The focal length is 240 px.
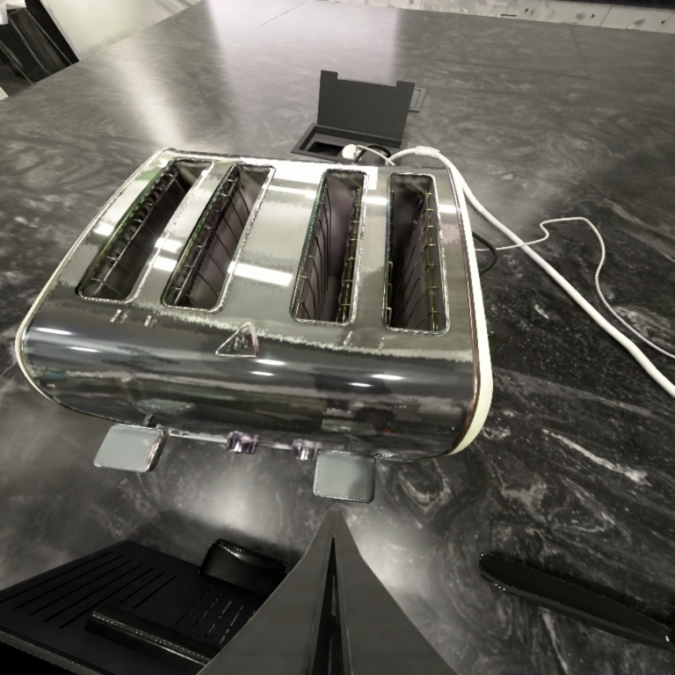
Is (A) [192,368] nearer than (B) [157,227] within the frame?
Yes

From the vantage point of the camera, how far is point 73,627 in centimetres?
13.2

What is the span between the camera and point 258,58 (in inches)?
28.34

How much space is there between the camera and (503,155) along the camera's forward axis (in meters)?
0.500

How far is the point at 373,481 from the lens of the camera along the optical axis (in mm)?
127

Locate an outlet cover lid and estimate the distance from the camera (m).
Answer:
(378,119), 0.514 m

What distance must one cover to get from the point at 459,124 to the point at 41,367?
79.5 centimetres

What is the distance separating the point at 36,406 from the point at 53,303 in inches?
10.08

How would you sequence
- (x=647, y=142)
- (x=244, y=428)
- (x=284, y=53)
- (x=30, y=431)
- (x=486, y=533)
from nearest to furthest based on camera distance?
(x=244, y=428)
(x=486, y=533)
(x=30, y=431)
(x=647, y=142)
(x=284, y=53)

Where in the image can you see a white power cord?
[671, 387]

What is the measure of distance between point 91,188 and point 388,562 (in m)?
0.735

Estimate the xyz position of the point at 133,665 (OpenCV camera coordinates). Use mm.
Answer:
(-103, 166, 122)

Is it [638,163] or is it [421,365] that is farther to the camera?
[638,163]

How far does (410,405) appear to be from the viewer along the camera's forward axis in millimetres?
120

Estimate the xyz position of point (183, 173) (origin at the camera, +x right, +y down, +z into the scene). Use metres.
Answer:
(-0.131, -0.139, 0.205)

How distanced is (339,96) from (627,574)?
82.0 cm

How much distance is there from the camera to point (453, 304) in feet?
0.432

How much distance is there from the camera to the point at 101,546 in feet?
0.728

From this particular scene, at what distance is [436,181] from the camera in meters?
0.181
